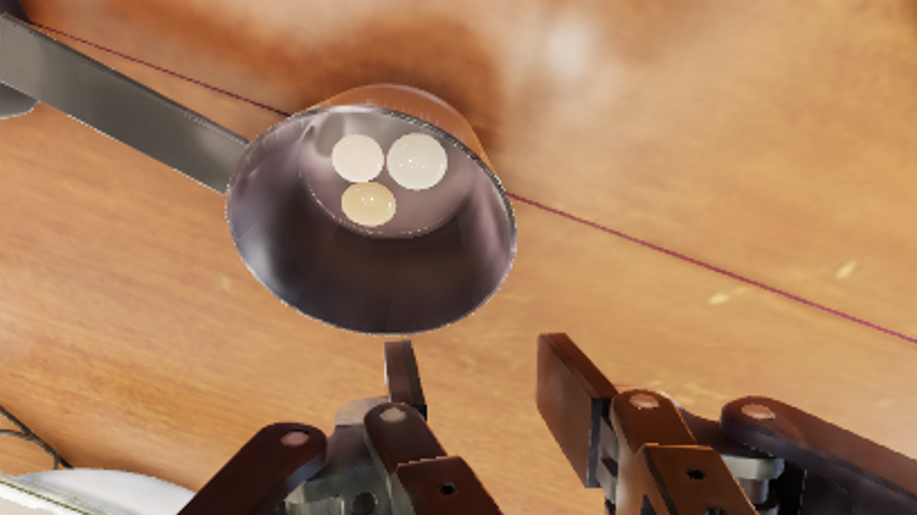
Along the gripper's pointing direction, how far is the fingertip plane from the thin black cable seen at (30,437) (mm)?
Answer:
The forward distance from the fingertips along the tool axis to the thin black cable seen at (30,437) is 180 millimeters.
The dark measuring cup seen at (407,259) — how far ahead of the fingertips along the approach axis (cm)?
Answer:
Only counting the approach direction, the dark measuring cup seen at (407,259) is forward of the fingertip plane by 7.5 centimeters.
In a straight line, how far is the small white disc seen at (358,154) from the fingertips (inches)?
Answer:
The small white disc seen at (358,154) is located 3.4 inches from the end effector's fingertips.
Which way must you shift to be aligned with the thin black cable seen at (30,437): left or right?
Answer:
Relative to my fingers, the thin black cable seen at (30,437) is on my left.
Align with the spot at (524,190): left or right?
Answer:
In this image, the spot at (524,190) sits on the gripper's right.
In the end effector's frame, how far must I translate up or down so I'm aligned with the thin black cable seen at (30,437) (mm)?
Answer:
In the tool frame, the vertical correction needed to align with the thin black cable seen at (30,437) is 121 millimeters down.
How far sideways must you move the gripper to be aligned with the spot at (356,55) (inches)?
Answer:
The sideways correction needed to align the end effector with the spot at (356,55) is 1.1 inches to the left.
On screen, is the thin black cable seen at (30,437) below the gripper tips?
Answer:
Yes.
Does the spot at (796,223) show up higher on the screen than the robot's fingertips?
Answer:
Yes.
